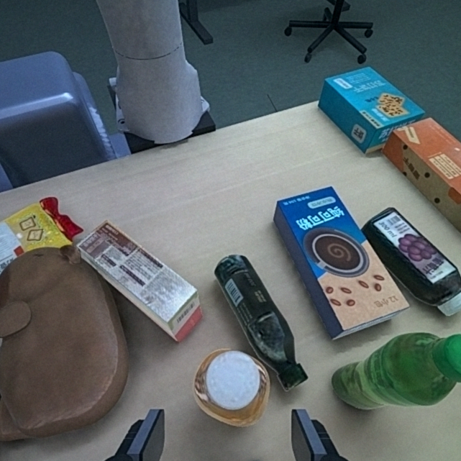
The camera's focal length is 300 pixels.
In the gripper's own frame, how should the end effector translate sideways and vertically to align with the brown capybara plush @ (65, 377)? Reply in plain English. The alignment correction needed for the brown capybara plush @ (65, 377) in the gripper's own frame is 167 millimeters left and 36 millimeters down.
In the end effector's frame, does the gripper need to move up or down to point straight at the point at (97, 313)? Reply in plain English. To aim directly at the point at (97, 313), the end effector must shift, in its own frame, up.
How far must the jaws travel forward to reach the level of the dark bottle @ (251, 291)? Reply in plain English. Along where the gripper points, the separation between its tips and the dark bottle @ (251, 291) is 207 millimeters.
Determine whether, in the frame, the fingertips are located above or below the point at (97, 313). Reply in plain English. The fingertips appear below the point at (97, 313) in the frame.
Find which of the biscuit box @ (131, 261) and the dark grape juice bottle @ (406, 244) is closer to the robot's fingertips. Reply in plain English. Out of the biscuit box @ (131, 261) and the dark grape juice bottle @ (406, 244), the TCP is closer to the biscuit box.
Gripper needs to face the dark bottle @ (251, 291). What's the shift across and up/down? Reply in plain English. Aiming the tool tip at the dark bottle @ (251, 291) without moving forward requires 26 millimeters right and 42 millimeters up.
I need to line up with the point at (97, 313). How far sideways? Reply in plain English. The arm's lateral step to align the jaws with the point at (97, 313) is 151 millimeters left.
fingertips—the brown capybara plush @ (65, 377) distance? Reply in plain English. Measured from the fingertips, the brown capybara plush @ (65, 377) is 221 millimeters away.
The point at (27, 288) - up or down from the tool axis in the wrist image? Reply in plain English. Judging by the wrist camera, the tool tip reaches alignment with the point at (27, 288) by moving up.
